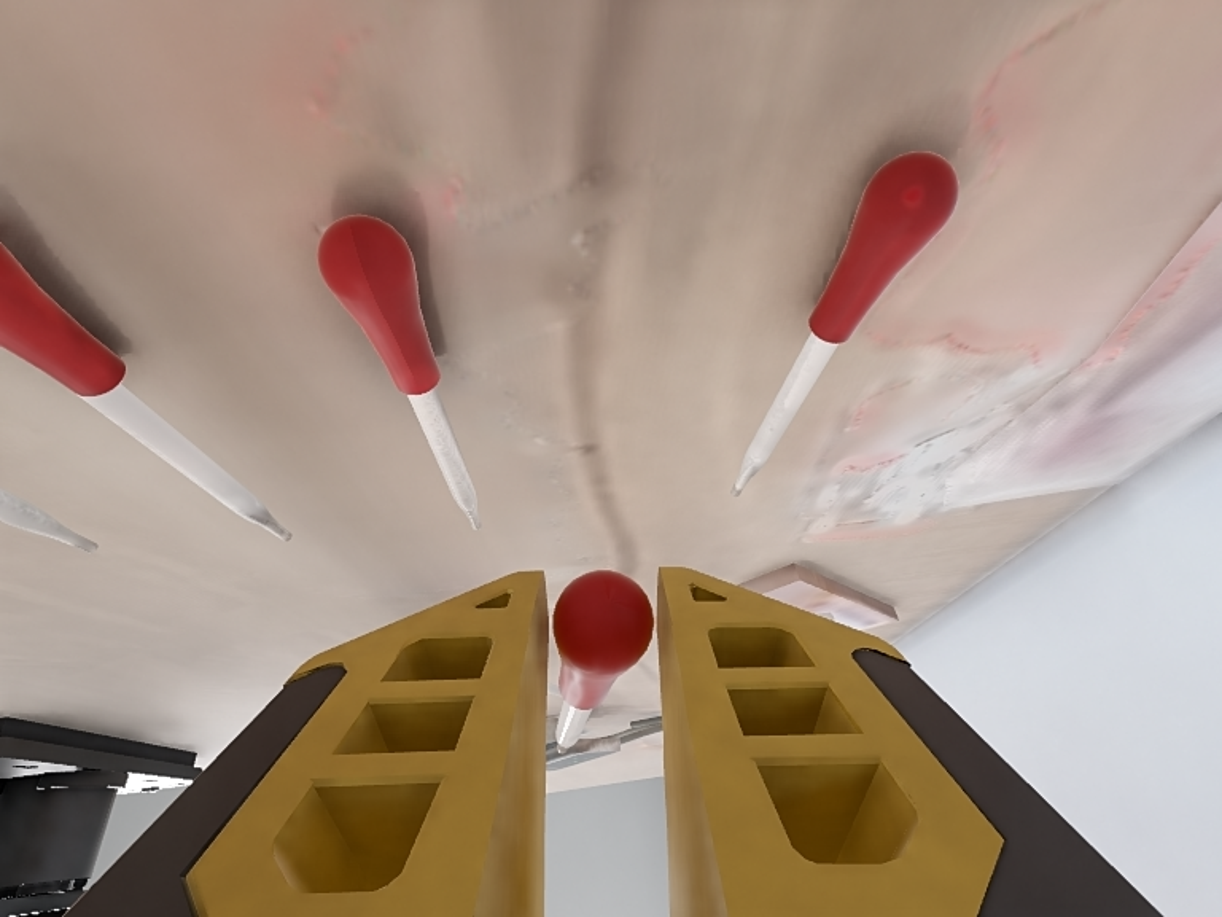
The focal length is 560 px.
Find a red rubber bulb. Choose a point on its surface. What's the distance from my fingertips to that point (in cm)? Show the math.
Where the fingertips would meet: at (601, 586), depth ≈ 9.4 cm
Red rubber bulb: at (591, 624), depth ≈ 7.9 cm
Forward = object depth − fingertip depth = 7.9 − 9.4 = -1.5 cm
Right of the fingertips ≈ -0.1 cm
Down from the fingertips ≈ 0.2 cm
Straight-line distance = √(forward² + right² + down²) = √((-1.5)² + (-0.1)² + 0.2²) = 1.5 cm
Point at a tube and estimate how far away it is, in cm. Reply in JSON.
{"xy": [143, 417], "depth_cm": 12.4}
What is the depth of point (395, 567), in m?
0.221
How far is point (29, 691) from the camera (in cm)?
28.7
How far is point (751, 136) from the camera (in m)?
0.097
